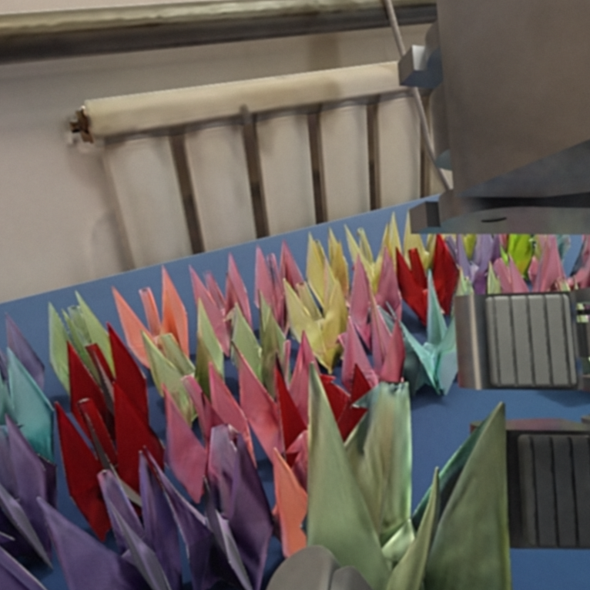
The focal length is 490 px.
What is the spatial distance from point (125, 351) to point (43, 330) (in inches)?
7.76

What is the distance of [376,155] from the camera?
0.643m

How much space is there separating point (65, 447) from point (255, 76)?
0.510m

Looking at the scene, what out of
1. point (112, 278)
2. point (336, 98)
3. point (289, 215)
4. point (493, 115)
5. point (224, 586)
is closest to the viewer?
point (493, 115)

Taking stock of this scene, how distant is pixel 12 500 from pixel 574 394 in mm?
279

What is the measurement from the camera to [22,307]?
46.5 centimetres

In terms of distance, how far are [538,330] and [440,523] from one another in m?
0.047

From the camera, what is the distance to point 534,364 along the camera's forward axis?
113 mm

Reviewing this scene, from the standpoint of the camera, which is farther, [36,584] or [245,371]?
[245,371]

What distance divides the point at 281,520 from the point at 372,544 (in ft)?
0.248

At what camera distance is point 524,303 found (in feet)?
0.375

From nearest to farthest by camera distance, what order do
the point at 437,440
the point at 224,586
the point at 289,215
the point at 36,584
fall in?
1. the point at 36,584
2. the point at 224,586
3. the point at 437,440
4. the point at 289,215

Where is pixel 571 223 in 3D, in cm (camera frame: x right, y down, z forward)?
(3.6, -0.9, 6.5)

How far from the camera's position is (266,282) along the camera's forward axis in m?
0.353

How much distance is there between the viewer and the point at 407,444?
123 mm

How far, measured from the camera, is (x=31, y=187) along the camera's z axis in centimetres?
53.4

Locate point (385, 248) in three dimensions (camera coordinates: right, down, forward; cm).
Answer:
(5.8, -3.0, 31.4)

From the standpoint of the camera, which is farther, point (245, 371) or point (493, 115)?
point (245, 371)

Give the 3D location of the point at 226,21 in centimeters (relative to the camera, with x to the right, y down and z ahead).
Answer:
(-7.0, -27.9, 49.1)

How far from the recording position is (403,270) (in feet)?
1.091

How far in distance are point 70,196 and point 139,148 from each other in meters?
0.109

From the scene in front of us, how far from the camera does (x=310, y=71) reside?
613 mm

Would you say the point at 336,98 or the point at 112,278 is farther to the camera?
the point at 336,98
